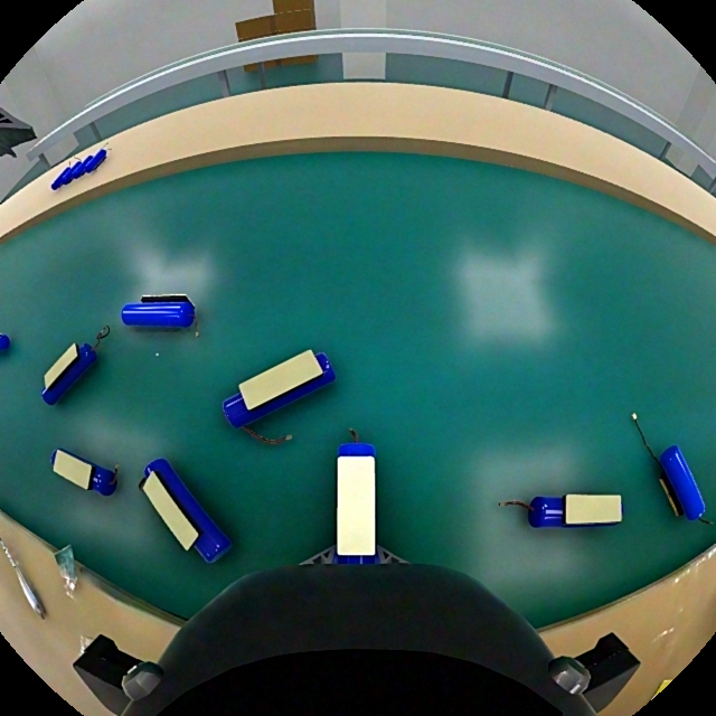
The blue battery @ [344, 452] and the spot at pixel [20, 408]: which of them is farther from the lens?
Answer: the spot at pixel [20, 408]
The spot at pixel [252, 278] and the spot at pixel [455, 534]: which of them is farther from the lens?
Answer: the spot at pixel [252, 278]
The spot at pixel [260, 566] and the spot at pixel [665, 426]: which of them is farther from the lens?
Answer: the spot at pixel [665, 426]
